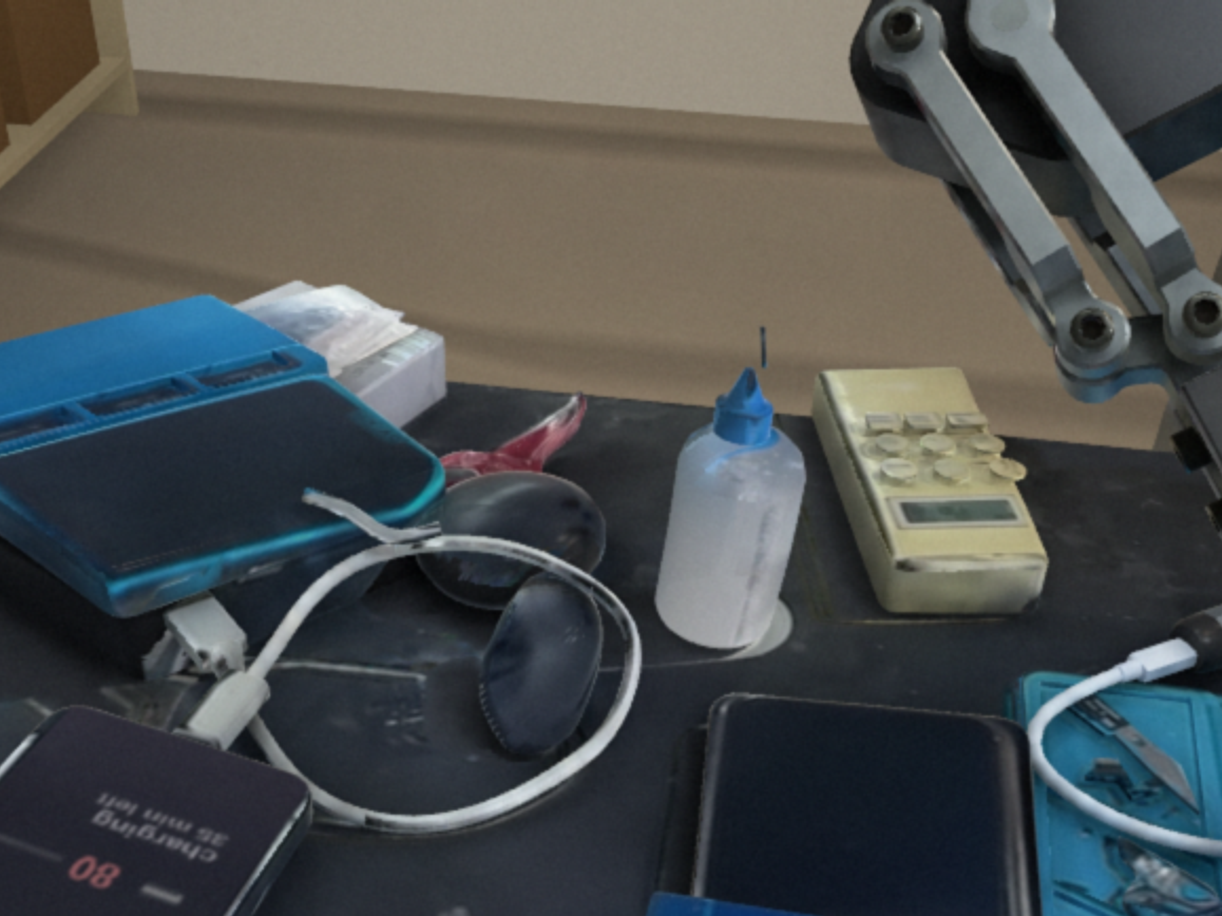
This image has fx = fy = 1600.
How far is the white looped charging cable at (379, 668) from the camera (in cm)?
43.9
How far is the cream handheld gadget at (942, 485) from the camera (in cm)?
50.6
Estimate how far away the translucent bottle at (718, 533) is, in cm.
45.2
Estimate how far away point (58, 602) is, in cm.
45.7
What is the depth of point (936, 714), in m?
0.431
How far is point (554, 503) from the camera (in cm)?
48.3
